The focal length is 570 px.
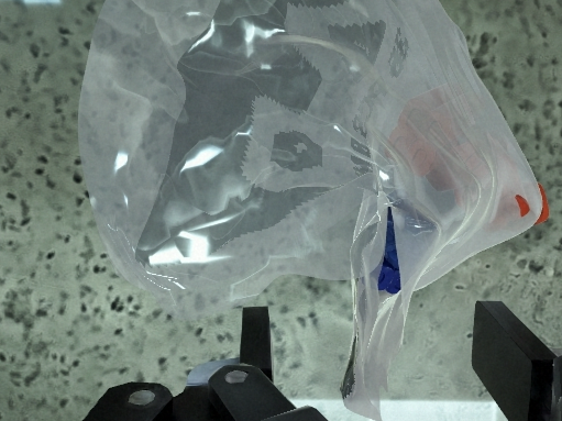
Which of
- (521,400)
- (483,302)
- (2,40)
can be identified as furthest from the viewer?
(2,40)

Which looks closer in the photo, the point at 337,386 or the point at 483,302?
the point at 483,302

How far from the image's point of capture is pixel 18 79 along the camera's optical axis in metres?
0.21

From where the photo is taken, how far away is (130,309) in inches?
8.47

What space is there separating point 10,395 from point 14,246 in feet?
0.18

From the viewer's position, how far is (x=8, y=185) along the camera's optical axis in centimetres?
21.1

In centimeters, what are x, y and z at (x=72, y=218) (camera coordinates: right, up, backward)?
(-7.6, -0.3, -21.2)

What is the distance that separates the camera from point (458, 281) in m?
0.22

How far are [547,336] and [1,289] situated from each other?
208 mm

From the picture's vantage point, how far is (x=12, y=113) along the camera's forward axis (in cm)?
20.9

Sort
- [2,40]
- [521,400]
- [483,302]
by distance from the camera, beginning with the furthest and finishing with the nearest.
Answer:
[2,40], [483,302], [521,400]

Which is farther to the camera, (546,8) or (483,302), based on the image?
(546,8)

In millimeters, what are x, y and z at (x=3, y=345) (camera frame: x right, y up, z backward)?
(-103, -50, -214)

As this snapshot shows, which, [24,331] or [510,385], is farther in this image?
[24,331]

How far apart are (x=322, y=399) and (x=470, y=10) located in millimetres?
157

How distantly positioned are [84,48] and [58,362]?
11.5 centimetres

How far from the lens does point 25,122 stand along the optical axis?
210mm

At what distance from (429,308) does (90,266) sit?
129 mm

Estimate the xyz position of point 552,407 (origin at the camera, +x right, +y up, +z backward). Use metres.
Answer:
(0.054, -0.039, -0.111)

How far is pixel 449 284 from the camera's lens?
21.8 centimetres

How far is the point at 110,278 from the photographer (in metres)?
0.21

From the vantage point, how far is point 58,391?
0.709 ft

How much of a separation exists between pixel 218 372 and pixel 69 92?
0.439 ft
